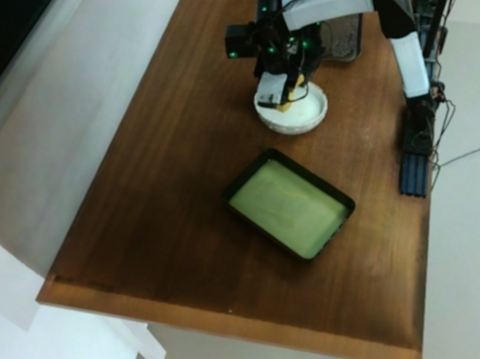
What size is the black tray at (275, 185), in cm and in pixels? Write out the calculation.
Physical size ≈ 26.5 cm
Edges: (244, 170), (335, 235)
Size in pixels = √((335 - 244)² + (235 - 170)²) = 112 px
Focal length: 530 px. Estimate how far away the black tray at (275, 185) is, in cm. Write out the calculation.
Distance from the camera = focal length × physical size / size in pixels = 530 × 26.5 / 112 = 125.4 cm
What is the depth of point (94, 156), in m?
1.295
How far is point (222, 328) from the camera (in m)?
1.097
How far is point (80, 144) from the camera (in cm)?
122.0
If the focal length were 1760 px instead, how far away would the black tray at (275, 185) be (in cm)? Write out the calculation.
Distance from the camera = focal length × physical size / size in pixels = 1760 × 26.5 / 112 = 416.4 cm
